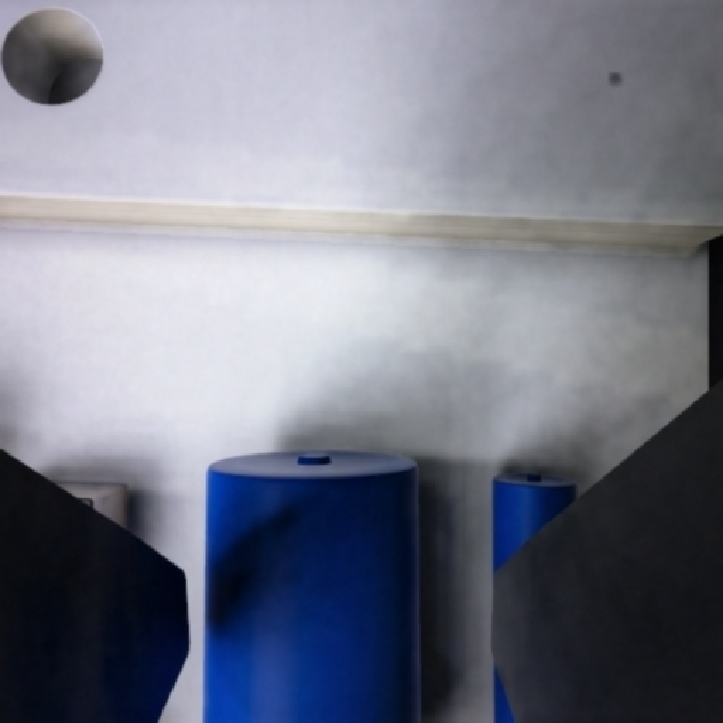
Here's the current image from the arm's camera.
The point at (6, 71) has a depth from the camera of 3.5 inches.
The camera sees the point at (507, 668) at a depth of 2.5 inches.
The point at (267, 513) lies at roughly 2.7 inches from the camera.
Looking through the camera, the point at (271, 65) is about 3.5 inches away.
The point at (429, 287) lies at roughly 4.0 inches from the camera.
